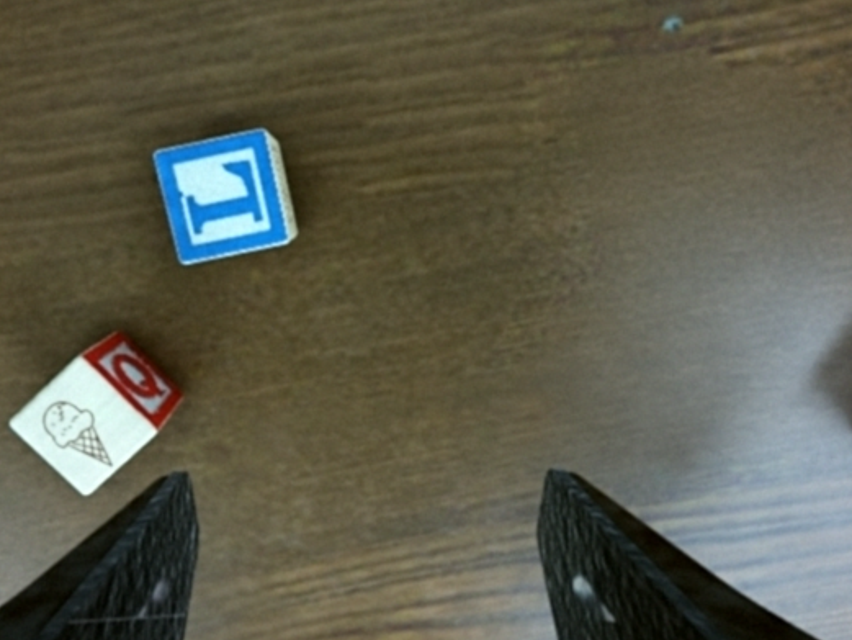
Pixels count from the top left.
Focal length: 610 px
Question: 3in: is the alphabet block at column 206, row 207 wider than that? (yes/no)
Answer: no

